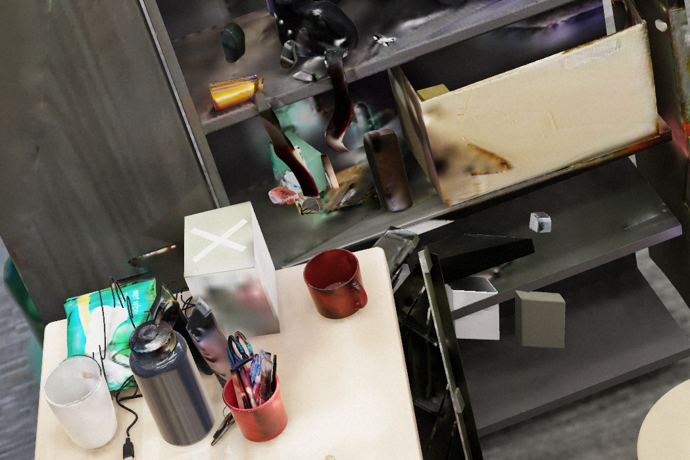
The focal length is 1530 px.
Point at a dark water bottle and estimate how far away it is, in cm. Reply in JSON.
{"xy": [192, 423], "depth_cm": 230.6}
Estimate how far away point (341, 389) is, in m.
2.358
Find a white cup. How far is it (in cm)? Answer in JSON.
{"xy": [72, 400], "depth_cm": 240.4}
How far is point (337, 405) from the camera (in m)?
2.336
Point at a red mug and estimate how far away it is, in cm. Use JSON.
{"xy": [335, 281], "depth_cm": 252.4}
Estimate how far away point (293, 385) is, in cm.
238.8
